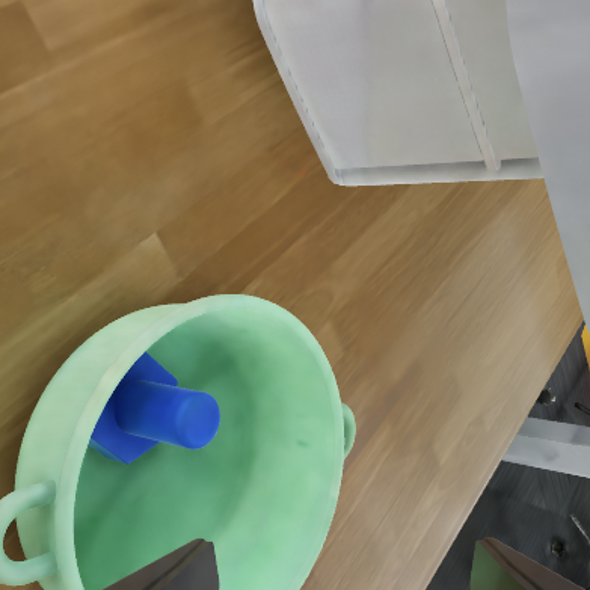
Work out how far left or right the point at column 391, row 329 is from the claw. In centimeters, please. No need to be exact. Answer: 3 cm right
Determine the axial distance between the fingertips and the point at column 337, row 442. In centimeters, please. No need to be exact. Answer: about 20 cm
how far is the point at column 279, row 198 in front of gripper along the direction its pointing
In centimeters, please. No need to be exact. Answer: about 30 cm
